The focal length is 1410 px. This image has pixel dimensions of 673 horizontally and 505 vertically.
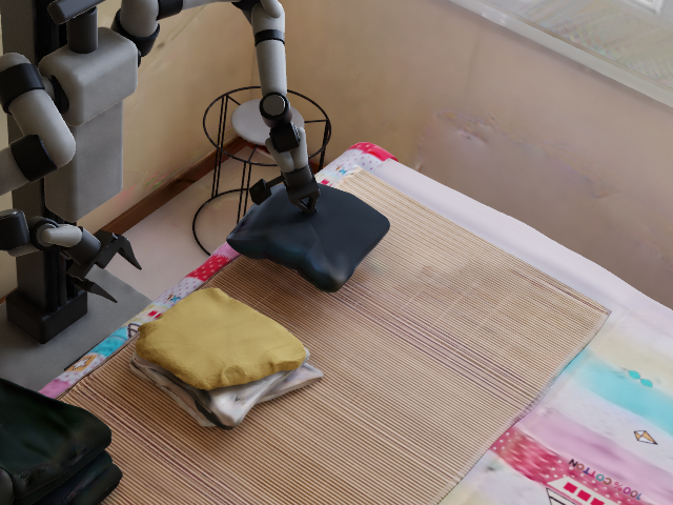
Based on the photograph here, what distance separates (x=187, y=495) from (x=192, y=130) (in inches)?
62.83

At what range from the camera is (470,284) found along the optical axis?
3192 mm

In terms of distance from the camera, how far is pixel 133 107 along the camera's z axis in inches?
147.69

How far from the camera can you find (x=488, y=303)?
3.152 metres

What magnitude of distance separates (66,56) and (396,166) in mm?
970

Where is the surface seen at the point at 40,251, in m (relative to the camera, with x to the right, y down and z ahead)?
(-0.679, -0.001, 3.236)

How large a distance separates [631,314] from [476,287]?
1.146 feet

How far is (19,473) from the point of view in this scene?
8.125ft

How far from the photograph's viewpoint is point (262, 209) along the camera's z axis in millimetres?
3129

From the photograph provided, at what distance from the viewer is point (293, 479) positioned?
275.0 cm

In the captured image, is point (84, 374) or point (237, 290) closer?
point (84, 374)

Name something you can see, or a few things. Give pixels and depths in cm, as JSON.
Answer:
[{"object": "mustard yellow folded garment", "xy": [203, 348], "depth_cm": 283.8}, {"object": "light grey folded garment", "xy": [160, 380], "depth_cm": 285.9}, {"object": "dark slate-blue folded garment", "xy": [273, 222], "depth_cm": 306.7}]

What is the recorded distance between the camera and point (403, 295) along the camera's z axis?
314.7cm

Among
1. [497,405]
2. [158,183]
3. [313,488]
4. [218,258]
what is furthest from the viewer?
[158,183]

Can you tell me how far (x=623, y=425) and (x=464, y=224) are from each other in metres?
0.655

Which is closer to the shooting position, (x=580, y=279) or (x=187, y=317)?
(x=187, y=317)

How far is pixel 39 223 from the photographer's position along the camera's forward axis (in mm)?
2506

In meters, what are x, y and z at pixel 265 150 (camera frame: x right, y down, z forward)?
(-0.216, -0.309, 4.300)
